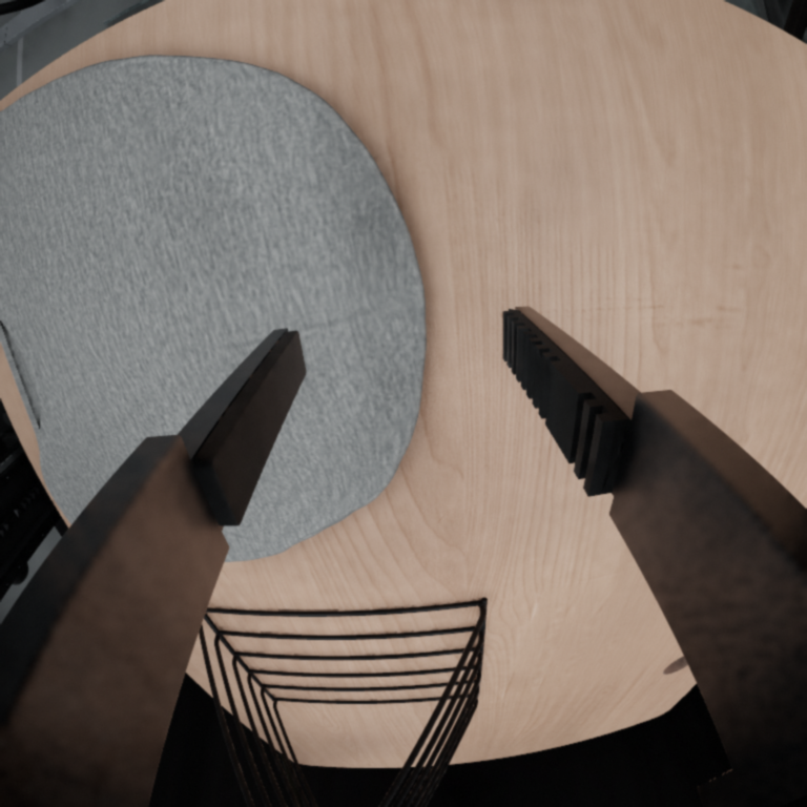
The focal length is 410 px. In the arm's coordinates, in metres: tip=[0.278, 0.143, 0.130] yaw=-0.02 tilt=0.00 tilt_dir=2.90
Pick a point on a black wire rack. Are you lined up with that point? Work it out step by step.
Black wire rack: pixel (467, 715)
Spot straight below the gripper: (400, 299)
Error right in the picture ≈ 0.023 m
Error up in the picture ≈ -0.305 m
Picture right, in the arm's axes = (cos(yaw), sin(yaw)) = (cos(-0.02), sin(-0.02)) = (1.000, -0.020)
Picture up, in the arm's axes = (-sin(yaw), cos(yaw)) = (0.020, 1.000)
Move = error right * picture right + error up * picture up = 0.023 * (1.000, -0.020) + (-0.305) * (0.020, 1.000) = (0.017, -0.305) m
New position = tip + move = (0.278, 0.143) + (0.017, -0.305) = (0.295, -0.162) m
Length of the move = sqrt(0.017^2 + (-0.305)^2) = 0.305 m
Lined up (within 0.02 m)? 0.305 >= 0.02, so no
